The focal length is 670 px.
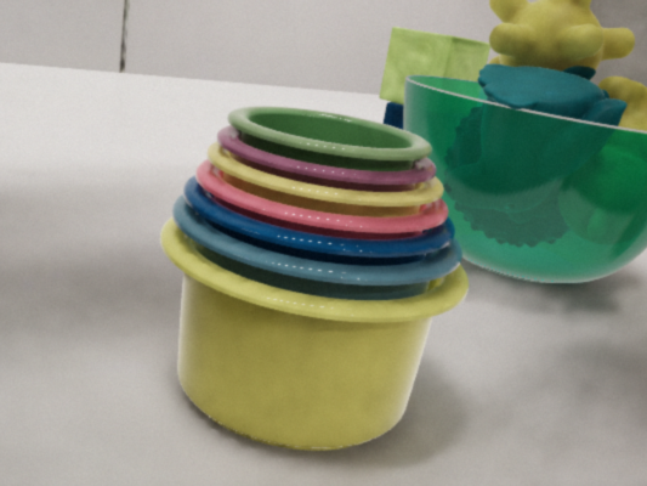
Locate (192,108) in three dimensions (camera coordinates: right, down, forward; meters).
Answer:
(-0.130, -0.133, 0.663)

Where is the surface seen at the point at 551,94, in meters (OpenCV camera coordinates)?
(0.094, -0.061, 0.280)

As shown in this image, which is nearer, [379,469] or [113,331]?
[379,469]

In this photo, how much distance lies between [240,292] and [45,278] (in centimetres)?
12.6

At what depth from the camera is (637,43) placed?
1.240m

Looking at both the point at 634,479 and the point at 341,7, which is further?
the point at 341,7

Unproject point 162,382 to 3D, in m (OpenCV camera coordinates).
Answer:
(-0.047, 0.041, 0.195)

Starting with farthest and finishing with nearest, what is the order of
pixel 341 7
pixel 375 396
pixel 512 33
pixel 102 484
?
pixel 341 7 > pixel 512 33 > pixel 375 396 > pixel 102 484

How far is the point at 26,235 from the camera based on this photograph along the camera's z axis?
282mm

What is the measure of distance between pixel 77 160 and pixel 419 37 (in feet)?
0.828

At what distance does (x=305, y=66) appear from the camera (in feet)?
3.279

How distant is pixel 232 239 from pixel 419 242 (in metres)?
0.045

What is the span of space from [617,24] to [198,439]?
1320mm

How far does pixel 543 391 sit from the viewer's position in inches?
9.06

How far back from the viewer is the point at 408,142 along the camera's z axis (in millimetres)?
184

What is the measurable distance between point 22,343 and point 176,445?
0.066 meters

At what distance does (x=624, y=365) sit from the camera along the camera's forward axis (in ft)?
0.861

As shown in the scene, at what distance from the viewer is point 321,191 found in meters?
0.153

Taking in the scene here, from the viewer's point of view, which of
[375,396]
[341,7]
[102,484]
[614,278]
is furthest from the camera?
[341,7]

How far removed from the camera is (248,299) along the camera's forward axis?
0.151 meters

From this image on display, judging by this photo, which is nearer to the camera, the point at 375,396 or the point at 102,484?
the point at 102,484

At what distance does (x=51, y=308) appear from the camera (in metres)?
0.225
